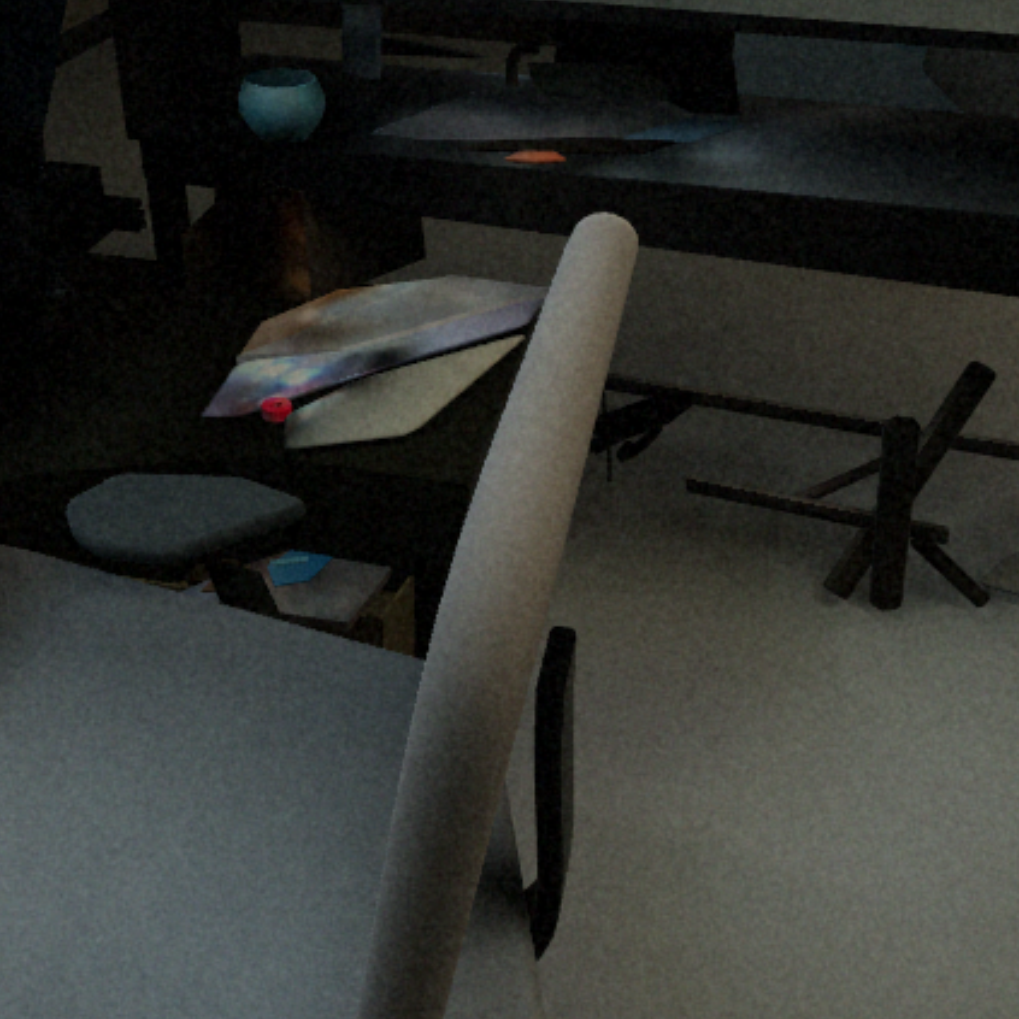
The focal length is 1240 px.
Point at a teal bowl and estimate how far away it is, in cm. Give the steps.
Position in the image: (271, 92)
Endpoints: (238, 105), (324, 105)
Apparent size = 324 - 238 = 86 px
Actual size ~ 10.8 cm
Distance from the camera = focal length * actual size / apparent size = 1240 * 10.8 / 86 = 155.7 cm
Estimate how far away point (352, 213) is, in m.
1.703
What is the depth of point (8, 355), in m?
1.535
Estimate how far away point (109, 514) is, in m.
1.198
